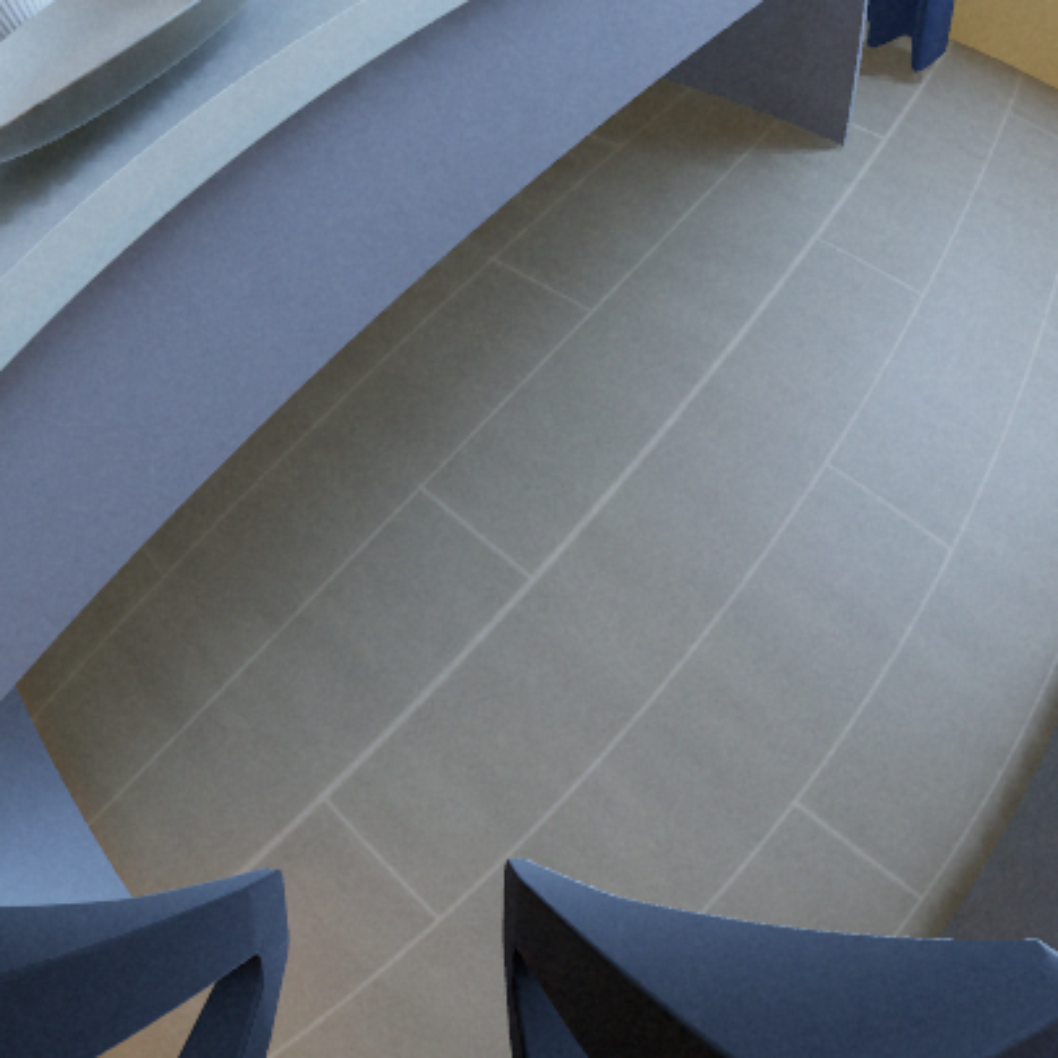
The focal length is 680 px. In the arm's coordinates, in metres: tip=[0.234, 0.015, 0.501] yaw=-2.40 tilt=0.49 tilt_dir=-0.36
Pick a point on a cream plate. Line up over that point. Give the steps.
Cream plate: pixel (126, 22)
Going straight down, the gripper lands at: (580, 822)
Error right in the image ≈ -0.158 m
Error up in the image ≈ 0.336 m
Image right, in the arm's axes = (cos(yaw), sin(yaw)) = (cos(-2.40), sin(-2.40)) = (-0.737, -0.675)
Image up, in the arm's axes = (-sin(yaw), cos(yaw)) = (0.675, -0.737)
Move = error right × image right + error up × image up = -0.158 × (-0.737, -0.675) + 0.336 × (0.675, -0.737) = (0.343, -0.141) m
Target = tip + move = (0.234, 0.015) + (0.343, -0.141) = (0.577, -0.126) m
Distance to move = √(0.343² + (-0.141)²) = 0.371 m
Lined up to begin with (within 0.02 m)? 0.371 ≥ 0.02, so no
